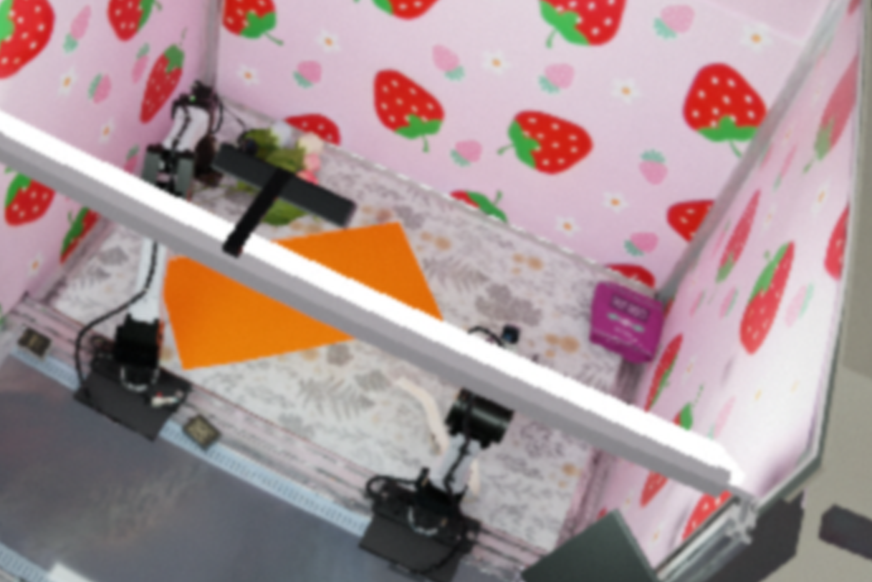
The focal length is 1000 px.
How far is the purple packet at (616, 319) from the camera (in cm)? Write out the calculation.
Real size ≈ 17.7 cm
Opposite edges: (588, 307), (661, 338)
Apparent size = √((661 - 588)² + (338 - 307)²) = 79 px
Distance = focal length · real size / apparent size = 1000 · 17.7 / 79 = 224.1 cm
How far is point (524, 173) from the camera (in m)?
2.23
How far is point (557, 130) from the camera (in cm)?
211.1
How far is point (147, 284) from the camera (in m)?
1.78
